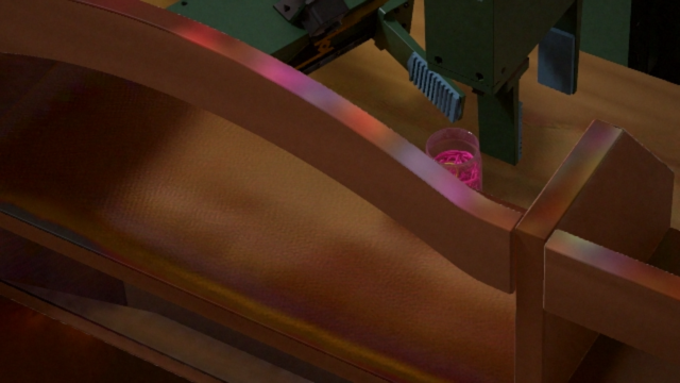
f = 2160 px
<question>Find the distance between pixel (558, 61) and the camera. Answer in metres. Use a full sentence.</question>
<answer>The depth of pixel (558, 61) is 1.27 meters.</answer>
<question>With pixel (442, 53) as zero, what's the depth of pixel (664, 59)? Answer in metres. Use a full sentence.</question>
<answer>Seen from the camera, pixel (664, 59) lies further off than pixel (442, 53) by about 1.00 meters.</answer>
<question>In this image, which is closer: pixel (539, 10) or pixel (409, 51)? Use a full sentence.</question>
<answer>Between pixel (539, 10) and pixel (409, 51), the one closer to the camera is pixel (539, 10).</answer>
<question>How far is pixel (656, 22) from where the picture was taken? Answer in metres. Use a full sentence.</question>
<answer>The distance from the camera to pixel (656, 22) is 2.11 meters.</answer>
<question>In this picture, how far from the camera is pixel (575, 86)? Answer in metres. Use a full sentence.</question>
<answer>The distance from the camera to pixel (575, 86) comes out to 1.28 meters.</answer>
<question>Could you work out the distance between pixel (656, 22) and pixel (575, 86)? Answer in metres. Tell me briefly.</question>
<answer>Straight-line distance, pixel (656, 22) to pixel (575, 86): 0.85 meters.</answer>
